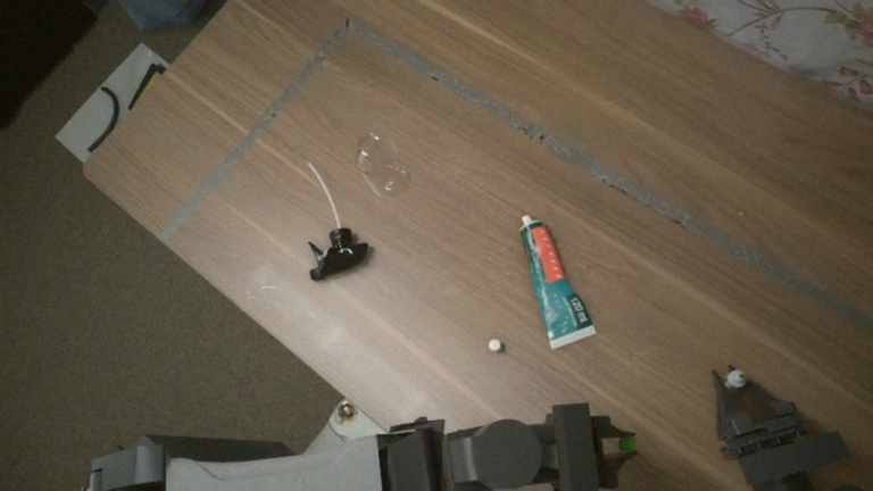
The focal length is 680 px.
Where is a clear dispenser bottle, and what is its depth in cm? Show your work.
Location: (373, 159)
Opposite edges: (363, 176), (400, 152)
Apparent span = √((400 - 363)² + (176 - 152)²) = 44 px
Actual span ≈ 5.9 cm
Depth = focal length · actual span / apparent span = 680 · 5.9 / 44 = 91.2 cm
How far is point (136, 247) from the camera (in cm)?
204.0
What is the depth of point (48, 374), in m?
1.97
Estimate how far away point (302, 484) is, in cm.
58.3
